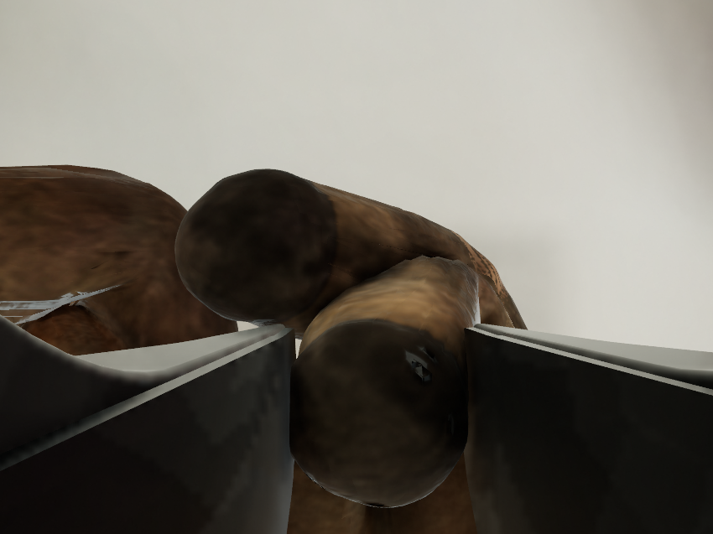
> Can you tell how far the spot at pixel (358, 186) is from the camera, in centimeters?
Approximately 27.6 centimeters
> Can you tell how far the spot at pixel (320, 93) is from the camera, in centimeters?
Approximately 28.0 centimeters
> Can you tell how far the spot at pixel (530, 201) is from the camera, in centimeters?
Approximately 27.7 centimeters
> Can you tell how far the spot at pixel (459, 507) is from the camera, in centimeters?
Approximately 12.0 centimeters
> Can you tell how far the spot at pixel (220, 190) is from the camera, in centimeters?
Approximately 11.2 centimeters
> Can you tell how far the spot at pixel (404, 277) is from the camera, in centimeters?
Approximately 11.6 centimeters
